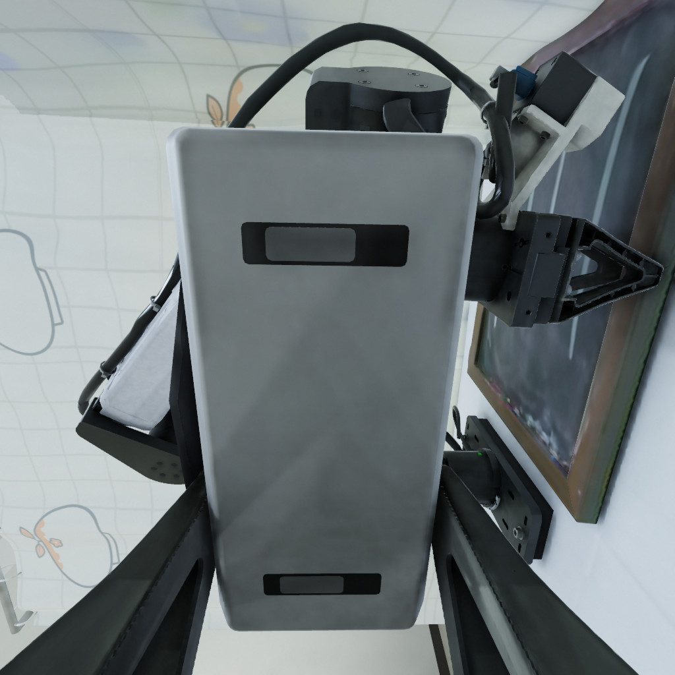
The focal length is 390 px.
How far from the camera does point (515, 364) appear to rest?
0.442m

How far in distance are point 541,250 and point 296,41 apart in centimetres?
36.5

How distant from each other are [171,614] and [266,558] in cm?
2.3

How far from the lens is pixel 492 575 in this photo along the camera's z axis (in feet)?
0.214

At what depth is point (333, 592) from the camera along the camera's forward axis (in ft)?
0.290

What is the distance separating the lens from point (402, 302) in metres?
0.066

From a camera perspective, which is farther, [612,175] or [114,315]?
[114,315]

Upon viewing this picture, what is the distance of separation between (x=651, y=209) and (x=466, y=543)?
276mm

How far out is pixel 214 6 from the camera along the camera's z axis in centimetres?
34.8

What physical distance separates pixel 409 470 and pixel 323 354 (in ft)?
0.100

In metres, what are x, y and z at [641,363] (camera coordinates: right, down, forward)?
(0.212, 0.018, 0.270)

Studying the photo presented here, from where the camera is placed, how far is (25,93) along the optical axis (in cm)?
51.6

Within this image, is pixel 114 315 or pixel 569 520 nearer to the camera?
pixel 569 520

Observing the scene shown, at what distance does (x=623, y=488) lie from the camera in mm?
295

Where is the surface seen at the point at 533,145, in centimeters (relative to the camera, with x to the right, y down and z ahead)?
(11.8, -11.6, 23.3)

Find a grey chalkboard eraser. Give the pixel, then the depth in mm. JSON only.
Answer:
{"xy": [313, 451], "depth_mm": 75}

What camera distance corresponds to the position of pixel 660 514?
0.261 metres

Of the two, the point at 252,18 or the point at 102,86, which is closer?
the point at 252,18
